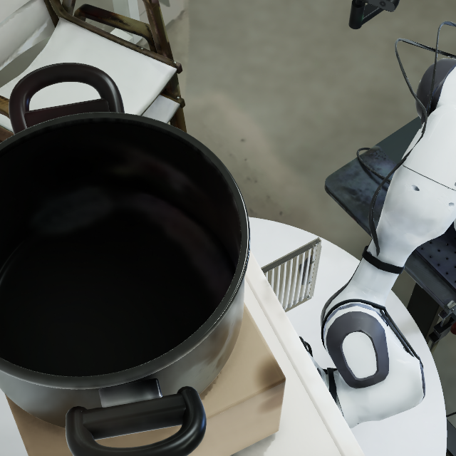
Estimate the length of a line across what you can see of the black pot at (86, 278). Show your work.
Actual span ≈ 25.9 cm
Edge pixels: (10, 398), (198, 140)
Span in the image = √((198 − 10)² + (398 − 140)²) = 319 px
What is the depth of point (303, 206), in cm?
288.8
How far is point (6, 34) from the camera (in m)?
2.530
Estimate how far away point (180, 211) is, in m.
0.855
